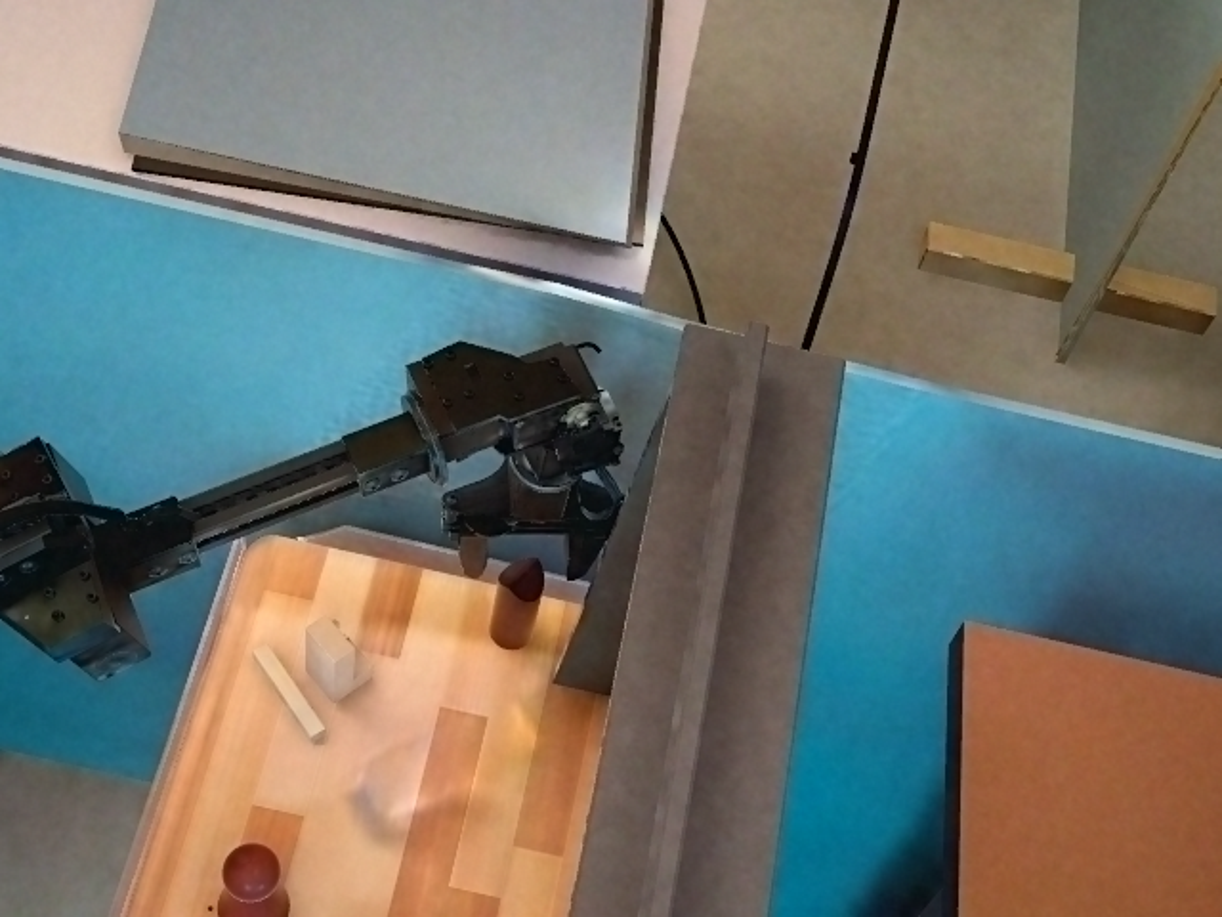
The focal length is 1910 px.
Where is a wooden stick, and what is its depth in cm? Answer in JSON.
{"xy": [308, 719], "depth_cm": 110.7}
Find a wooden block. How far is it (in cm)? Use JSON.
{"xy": [338, 665], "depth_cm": 108.4}
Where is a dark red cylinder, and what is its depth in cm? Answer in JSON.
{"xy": [520, 597], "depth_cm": 110.1}
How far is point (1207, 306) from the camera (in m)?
2.041
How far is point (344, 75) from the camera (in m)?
1.147
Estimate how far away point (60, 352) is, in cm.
117.9
